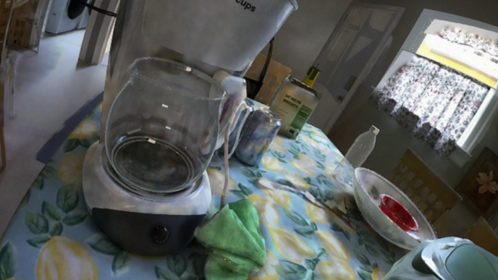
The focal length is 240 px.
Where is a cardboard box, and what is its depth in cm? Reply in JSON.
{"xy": [294, 118], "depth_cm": 81.8}
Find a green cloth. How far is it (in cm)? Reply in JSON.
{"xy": [219, 234], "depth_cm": 27.1}
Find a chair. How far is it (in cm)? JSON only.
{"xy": [422, 168], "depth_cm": 112.0}
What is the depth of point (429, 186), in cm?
105.7
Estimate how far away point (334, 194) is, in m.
0.65
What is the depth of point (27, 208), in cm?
17.3
